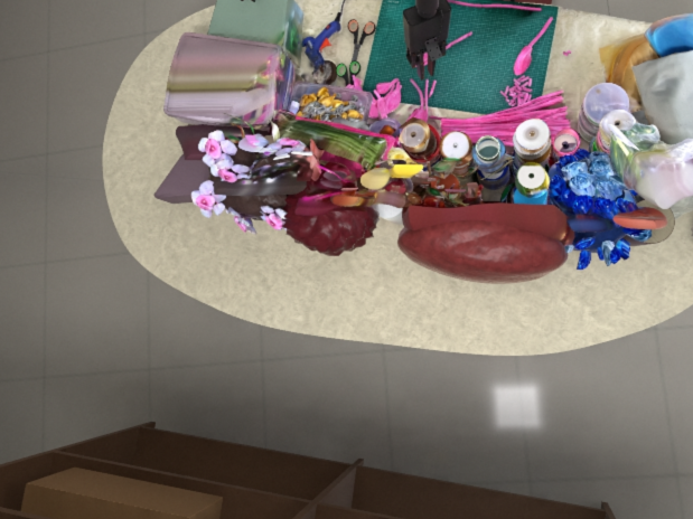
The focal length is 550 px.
**Question:** Next, the distance between the dark red bag seen at (431, 242) and the pinkish translucent box seen at (230, 64). Tell me briefly.
**Answer:** Straight line: 0.68m.

**Question:** nearer the camera? the surface at (588, 122) or the pinkish translucent box seen at (230, 64)
Answer in a sentence.
**Answer:** The surface at (588, 122) is nearer the lens.

**Question:** Give me the depth of the surface at (581, 56). Tell me briefly.
**Answer:** 1.26m, roughly.

**Question:** From where the camera stands, is the surface at (111, 161) or the surface at (365, 400) closer? Tell me briefly.
**Answer:** The surface at (111, 161), I think.

**Question:** Need to know how much deeper the green cutting mat seen at (496, 45) is than the dark red bag seen at (431, 242). Answer in a sentence.
**Answer:** The gap is 0.25m.

**Question:** Could you tell me how far apart the surface at (581, 56) and the green cutting mat seen at (496, 45) really are? Answer in a sentence.
**Answer:** They're about 0.21m apart.

